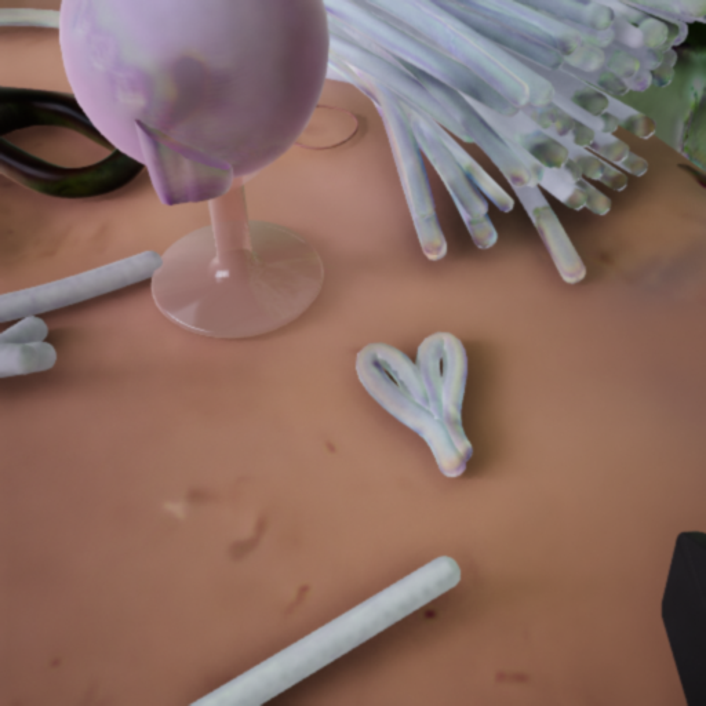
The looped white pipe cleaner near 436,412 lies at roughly 179 millimetres from the camera.
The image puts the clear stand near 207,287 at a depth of 212 millimetres.
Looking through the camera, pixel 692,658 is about 91 millimetres away.
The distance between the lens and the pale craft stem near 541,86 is 203 millimetres.
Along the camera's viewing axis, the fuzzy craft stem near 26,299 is 206 millimetres out.
